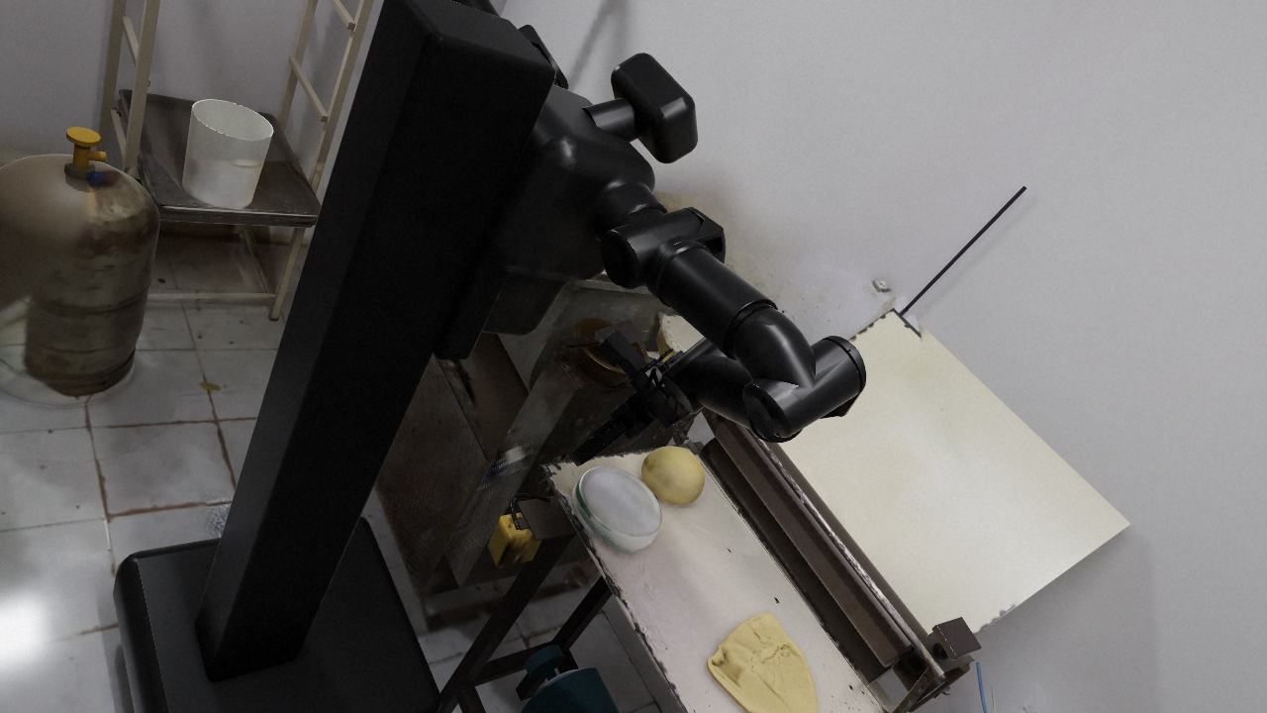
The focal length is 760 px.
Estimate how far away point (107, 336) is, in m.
2.03
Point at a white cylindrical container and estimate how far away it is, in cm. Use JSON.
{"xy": [216, 173], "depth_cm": 208.5}
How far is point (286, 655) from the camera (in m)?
1.61
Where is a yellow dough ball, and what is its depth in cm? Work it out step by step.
Location: (682, 469)
Edges: (651, 452), (697, 498)
Size in pixels = sqrt((697 - 651)^2 + (498 - 452)^2) = 65 px
Physical size ≈ 12.4 cm
Depth = focal length * physical size / size in pixels = 760 * 12.4 / 65 = 145.0 cm
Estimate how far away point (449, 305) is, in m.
1.13
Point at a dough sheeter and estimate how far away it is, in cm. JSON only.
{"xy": [793, 535], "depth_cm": 138.5}
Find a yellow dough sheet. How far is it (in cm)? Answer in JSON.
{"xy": [761, 646], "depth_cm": 126.3}
